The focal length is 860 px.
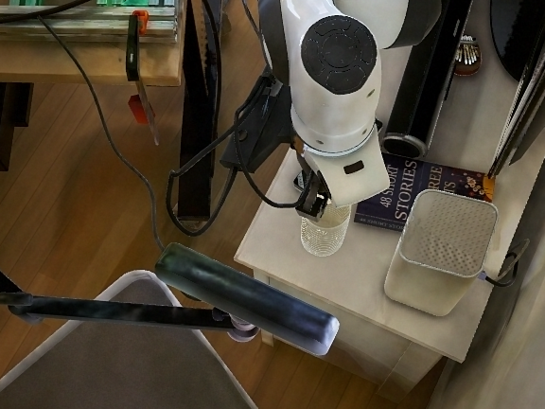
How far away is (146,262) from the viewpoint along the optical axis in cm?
191.2

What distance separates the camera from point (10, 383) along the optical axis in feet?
4.394

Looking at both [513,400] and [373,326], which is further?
[373,326]

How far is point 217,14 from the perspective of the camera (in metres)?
1.928

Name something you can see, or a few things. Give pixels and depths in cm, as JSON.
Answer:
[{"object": "black soundbar", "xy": [437, 65], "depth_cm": 126.6}, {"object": "white router", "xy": [455, 235], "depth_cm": 105.1}]

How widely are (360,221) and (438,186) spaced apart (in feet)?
0.412

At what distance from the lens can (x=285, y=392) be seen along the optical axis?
1810 mm

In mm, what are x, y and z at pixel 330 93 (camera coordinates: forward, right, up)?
(764, 52, 99)

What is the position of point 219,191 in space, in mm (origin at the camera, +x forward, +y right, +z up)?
(1969, -123, 29)

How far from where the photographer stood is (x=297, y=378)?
1.820 metres

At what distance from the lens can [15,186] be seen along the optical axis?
1980 mm

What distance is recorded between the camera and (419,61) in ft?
4.187

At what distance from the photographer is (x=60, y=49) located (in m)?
1.234

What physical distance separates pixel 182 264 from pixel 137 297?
2.072 feet

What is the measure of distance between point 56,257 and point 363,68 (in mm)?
1311

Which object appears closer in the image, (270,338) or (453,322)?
(453,322)

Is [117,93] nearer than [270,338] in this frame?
No

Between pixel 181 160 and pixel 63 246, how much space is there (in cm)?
35.6
